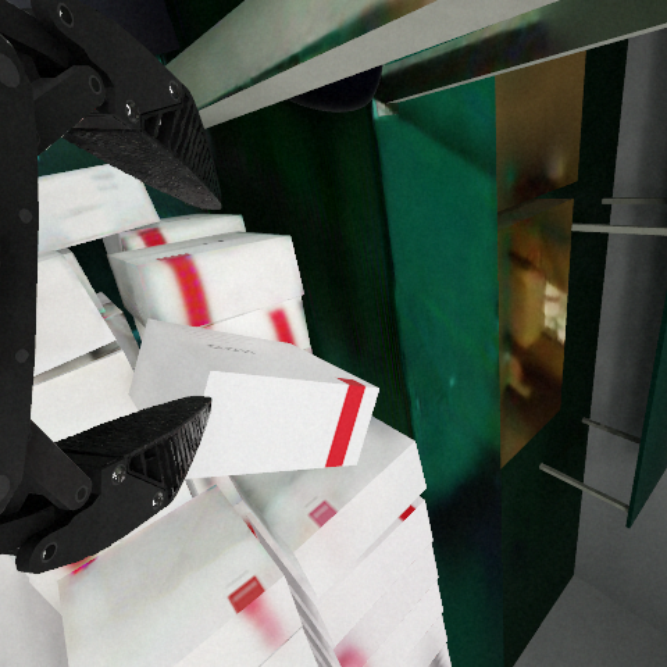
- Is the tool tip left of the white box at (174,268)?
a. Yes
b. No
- b
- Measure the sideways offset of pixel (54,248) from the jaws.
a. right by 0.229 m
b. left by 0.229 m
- b
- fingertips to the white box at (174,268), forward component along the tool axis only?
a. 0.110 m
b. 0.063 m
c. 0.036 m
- a
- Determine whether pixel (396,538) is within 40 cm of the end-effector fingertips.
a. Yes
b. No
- a
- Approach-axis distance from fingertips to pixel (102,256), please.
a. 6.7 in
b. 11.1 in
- b
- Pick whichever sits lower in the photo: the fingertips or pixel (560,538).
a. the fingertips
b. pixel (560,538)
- b
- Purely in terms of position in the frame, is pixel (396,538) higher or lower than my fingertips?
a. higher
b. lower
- b
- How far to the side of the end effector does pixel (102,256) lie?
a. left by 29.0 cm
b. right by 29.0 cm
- a
